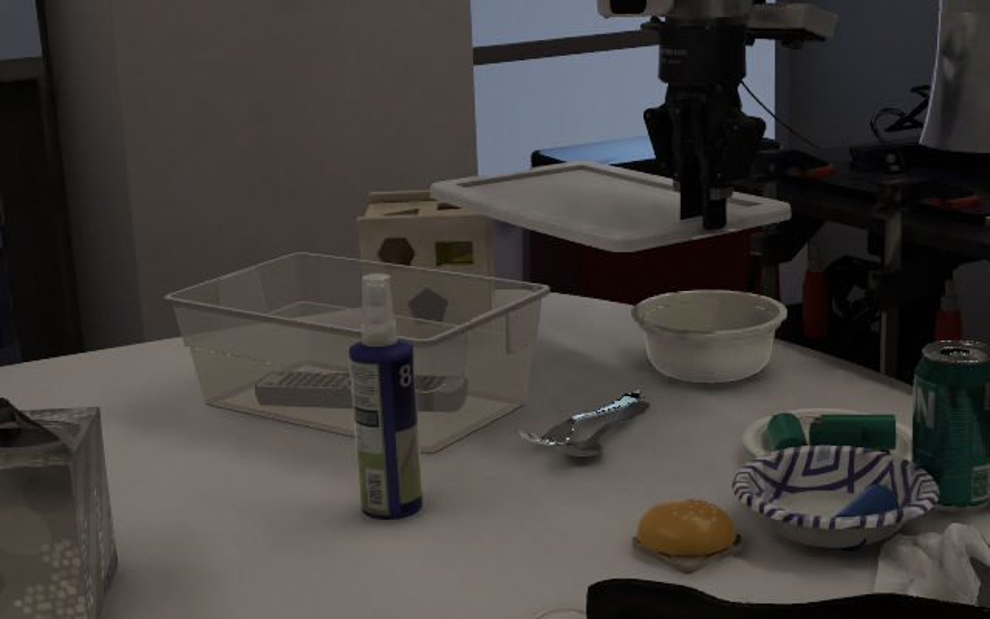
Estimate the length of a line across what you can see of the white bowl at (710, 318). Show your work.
Physical size: about 12.8 cm
Edge pixels: (643, 335), (774, 335)
Apparent size = 774 - 643 = 131 px
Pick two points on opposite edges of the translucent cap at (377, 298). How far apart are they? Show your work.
Physical size: about 3.8 cm
Edge pixels: (377, 274), (377, 323)
Apparent size = 323 - 274 = 49 px
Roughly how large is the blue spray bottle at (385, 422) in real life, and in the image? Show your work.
Physical size: about 14.1 cm
Edge pixels: (380, 346), (393, 519)
Apparent size = sqrt((393 - 380)^2 + (519 - 346)^2) = 173 px
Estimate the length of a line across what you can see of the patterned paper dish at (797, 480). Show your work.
Physical size: about 14.7 cm
Edge pixels: (736, 496), (938, 496)
Apparent size = 938 - 736 = 202 px
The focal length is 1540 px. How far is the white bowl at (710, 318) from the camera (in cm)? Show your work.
Distance from the camera = focal length * physical size / apparent size = 1540 * 12.8 / 131 = 150.5 cm
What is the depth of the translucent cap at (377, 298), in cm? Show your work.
Distance from the camera = focal length * physical size / apparent size = 1540 * 3.8 / 49 = 119.4 cm
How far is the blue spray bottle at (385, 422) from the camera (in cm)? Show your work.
Distance from the camera = focal length * physical size / apparent size = 1540 * 14.1 / 173 = 125.5 cm
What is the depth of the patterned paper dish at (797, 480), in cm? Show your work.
Distance from the camera = focal length * physical size / apparent size = 1540 * 14.7 / 202 = 112.1 cm
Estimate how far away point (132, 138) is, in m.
2.74
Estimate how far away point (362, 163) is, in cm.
295.4
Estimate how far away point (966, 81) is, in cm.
157.3
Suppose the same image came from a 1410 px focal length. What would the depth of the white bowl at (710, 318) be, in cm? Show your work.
Distance from the camera = focal length * physical size / apparent size = 1410 * 12.8 / 131 = 137.8 cm
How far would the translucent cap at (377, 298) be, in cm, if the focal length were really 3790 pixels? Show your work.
Distance from the camera = focal length * physical size / apparent size = 3790 * 3.8 / 49 = 293.9 cm
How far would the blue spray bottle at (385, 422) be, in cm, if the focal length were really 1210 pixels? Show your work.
Distance from the camera = focal length * physical size / apparent size = 1210 * 14.1 / 173 = 98.6 cm
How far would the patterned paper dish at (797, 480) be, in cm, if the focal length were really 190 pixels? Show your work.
Distance from the camera = focal length * physical size / apparent size = 190 * 14.7 / 202 = 13.8 cm
